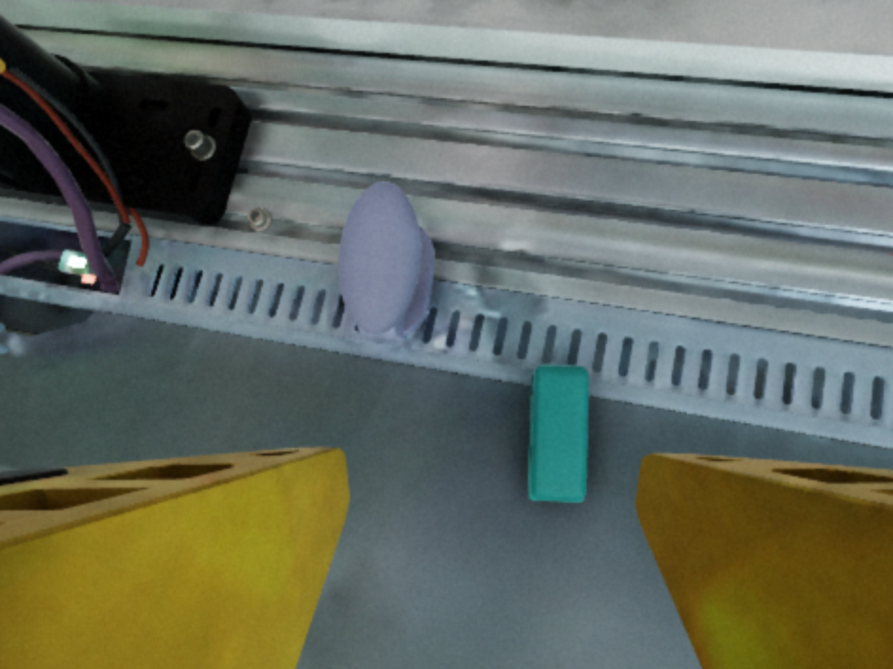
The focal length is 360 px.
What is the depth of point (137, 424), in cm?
17.1
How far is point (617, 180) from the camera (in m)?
0.167
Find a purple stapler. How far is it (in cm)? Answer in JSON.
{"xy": [400, 280], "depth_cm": 13.8}
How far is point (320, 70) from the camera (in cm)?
20.9
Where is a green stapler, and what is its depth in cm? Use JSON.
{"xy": [545, 482], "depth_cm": 13.2}
